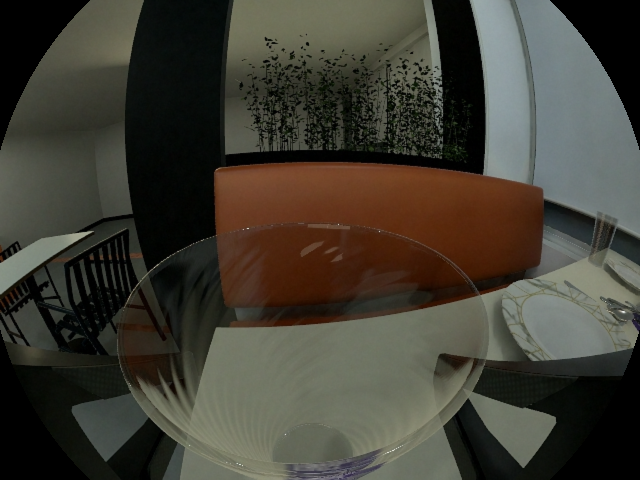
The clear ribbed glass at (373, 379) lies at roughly 0.091 m from the camera.
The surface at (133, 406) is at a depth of 0.647 m.
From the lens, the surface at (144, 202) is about 0.627 m away.
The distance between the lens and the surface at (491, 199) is 0.675 m.
